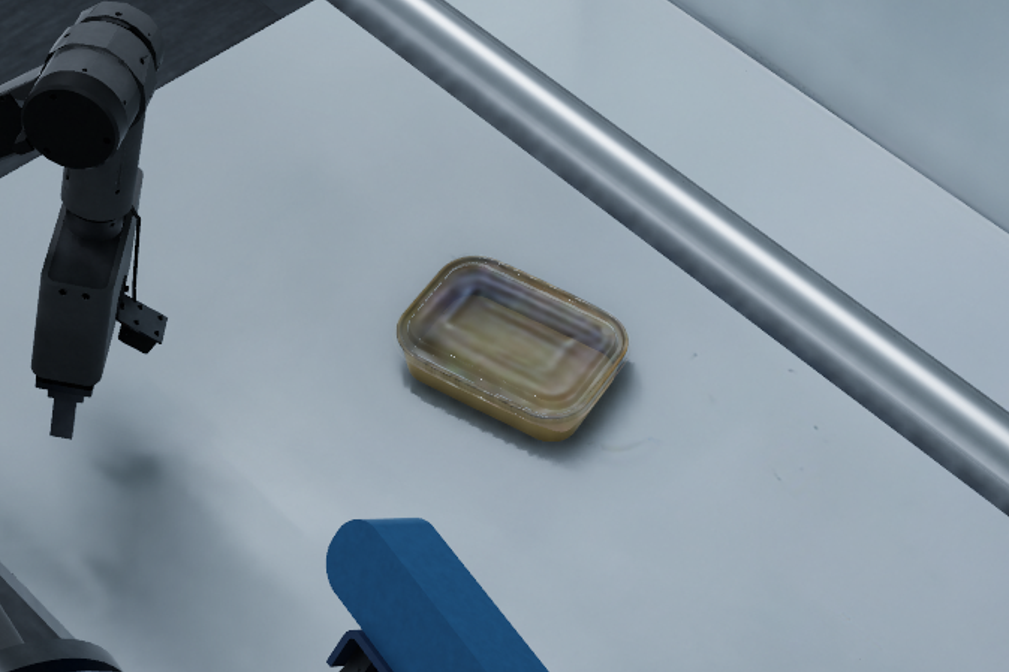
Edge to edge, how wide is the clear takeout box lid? Roughly 0.17 m
